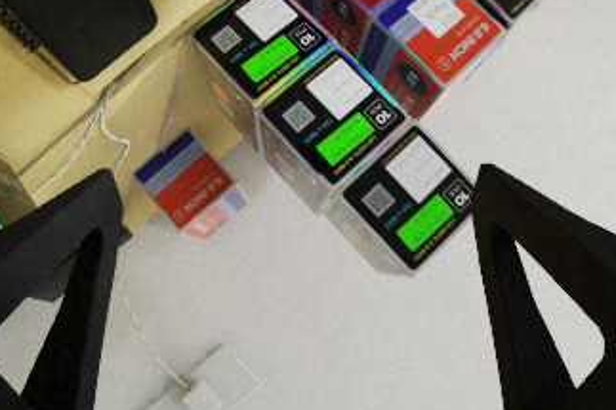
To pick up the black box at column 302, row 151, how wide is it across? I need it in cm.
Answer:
9.5 cm, roughly.
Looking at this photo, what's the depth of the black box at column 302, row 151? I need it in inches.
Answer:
Close to 16.0 in.
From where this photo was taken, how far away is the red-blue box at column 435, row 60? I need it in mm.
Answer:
Looks like 428 mm.
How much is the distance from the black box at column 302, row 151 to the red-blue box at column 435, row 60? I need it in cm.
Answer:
Looks like 14.7 cm.
